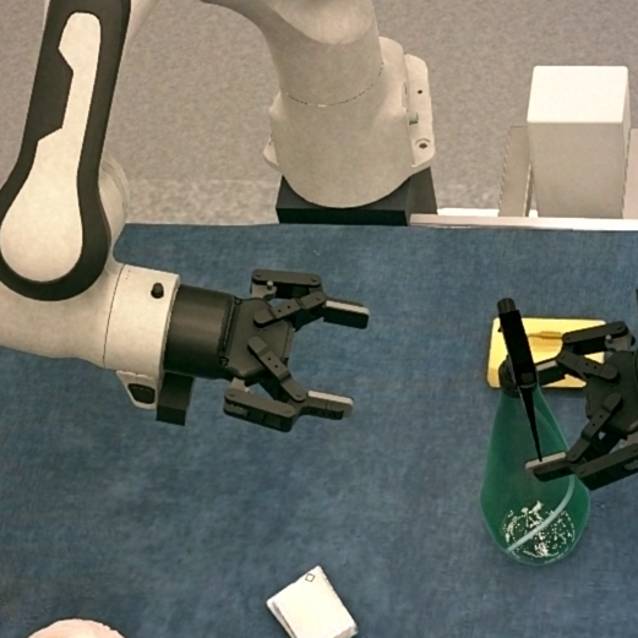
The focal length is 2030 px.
Length of the straight line joining pixel (138, 56) and the white box at (314, 626), in feet? Return JSON.
Answer:
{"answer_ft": 6}
Which of these is closer to the viewer: the white box at (314, 626) or pixel (371, 186)? Return JSON.
Answer:
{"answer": "white box at (314, 626)"}
So how far away from us is pixel (238, 312) in this picture, in feet? Return JSON.
Answer:
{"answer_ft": 6}
Quick sanity check: pixel (360, 459) more than 10 feet out from the camera? Return JSON.
Answer:
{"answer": false}
From where this photo was taken, how far away is pixel (262, 589), in feet? Return JSON.
Answer:
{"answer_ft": 6}
Order pixel (138, 56) and pixel (500, 279) by distance to the camera: which is closest? Return JSON.
Answer:
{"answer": "pixel (500, 279)"}
Pixel (612, 540): less than 4 feet from camera? Return JSON.
Answer:
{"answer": false}
